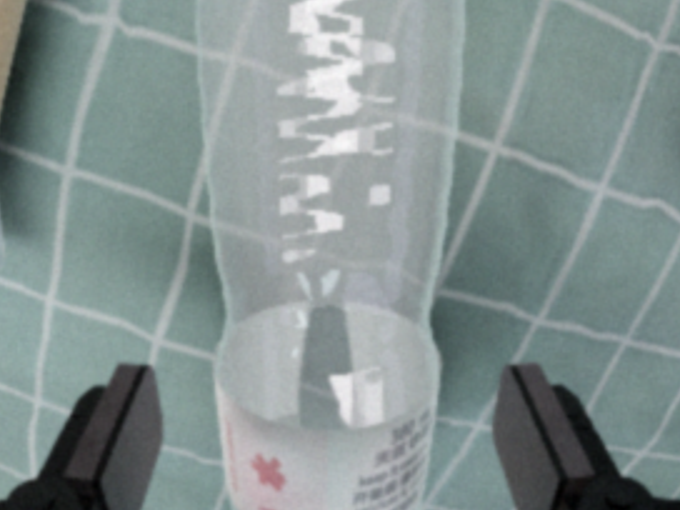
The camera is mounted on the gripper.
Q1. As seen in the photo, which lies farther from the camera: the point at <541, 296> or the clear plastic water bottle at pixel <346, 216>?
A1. the point at <541, 296>

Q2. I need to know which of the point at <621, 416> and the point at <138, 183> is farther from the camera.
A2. the point at <621, 416>

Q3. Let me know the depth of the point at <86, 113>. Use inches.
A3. about 6.5 inches

